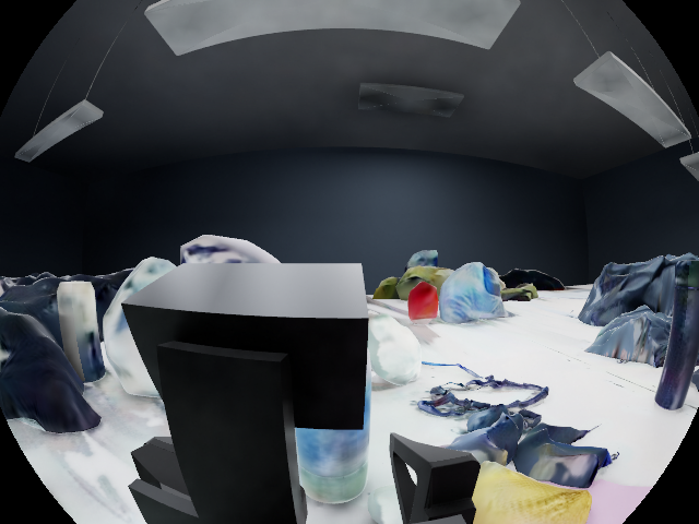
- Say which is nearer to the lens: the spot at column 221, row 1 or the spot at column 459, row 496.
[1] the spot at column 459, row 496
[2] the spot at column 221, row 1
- 1
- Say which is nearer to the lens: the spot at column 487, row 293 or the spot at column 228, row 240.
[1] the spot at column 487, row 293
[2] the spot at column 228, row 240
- 2
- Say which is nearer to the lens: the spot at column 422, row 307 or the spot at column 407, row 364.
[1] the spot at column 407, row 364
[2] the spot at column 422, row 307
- 1
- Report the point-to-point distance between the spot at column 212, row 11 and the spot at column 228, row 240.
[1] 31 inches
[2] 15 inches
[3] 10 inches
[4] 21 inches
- 1
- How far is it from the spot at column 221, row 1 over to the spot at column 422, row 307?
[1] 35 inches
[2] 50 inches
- 2
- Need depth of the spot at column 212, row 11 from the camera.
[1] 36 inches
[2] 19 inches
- 2
